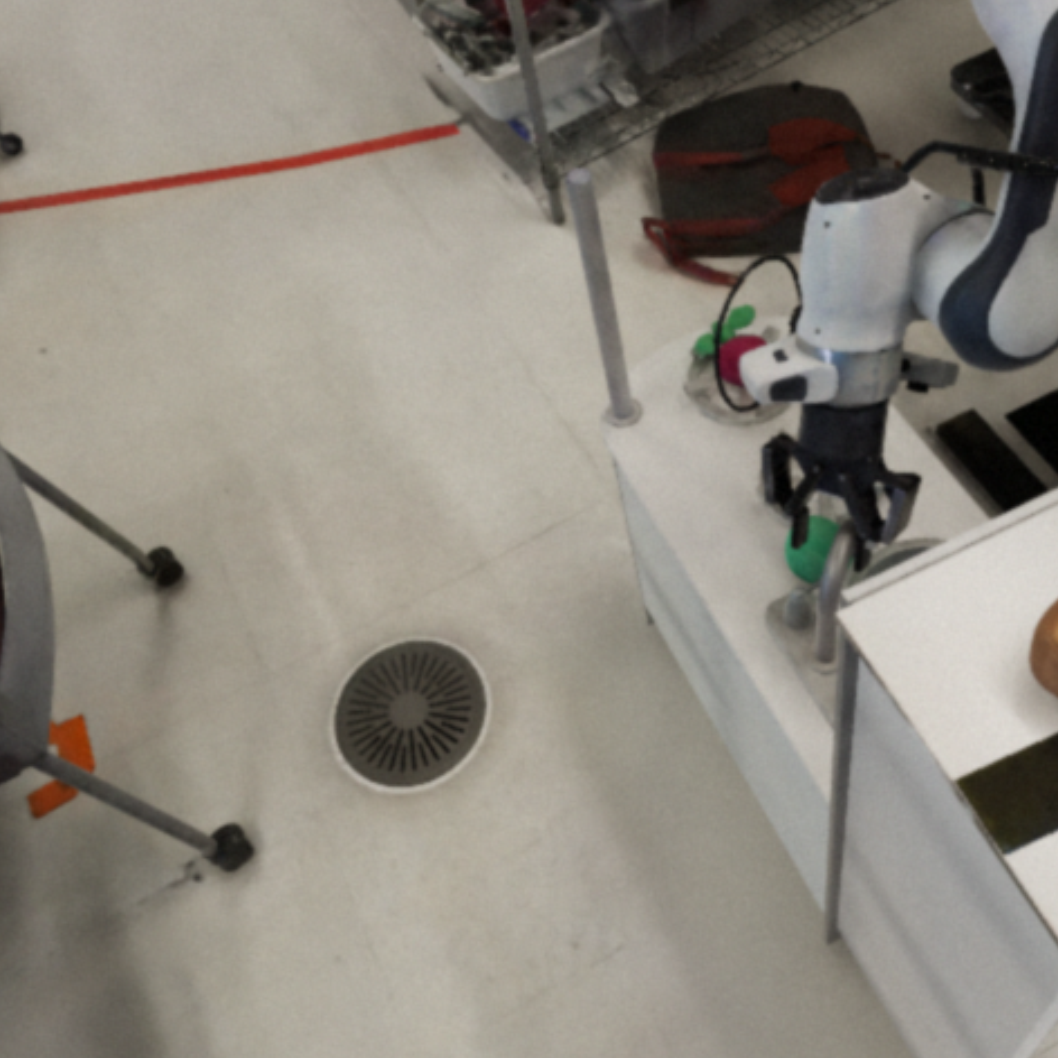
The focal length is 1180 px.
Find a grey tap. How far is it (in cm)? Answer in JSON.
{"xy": [828, 653], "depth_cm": 112.4}
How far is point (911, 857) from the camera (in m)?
0.95
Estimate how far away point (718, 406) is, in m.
1.36
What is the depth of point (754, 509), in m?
1.28
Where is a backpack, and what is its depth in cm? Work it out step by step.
Position in the image: (704, 153)
Edge pixels: (643, 227), (864, 123)
Size in the image = sqrt((864 - 643)**2 + (227 - 123)**2) = 244 px
Actual size ~ 44.1 cm
Depth = focal length * actual size / size in the image = 1180 * 44.1 / 244 = 213.3 cm
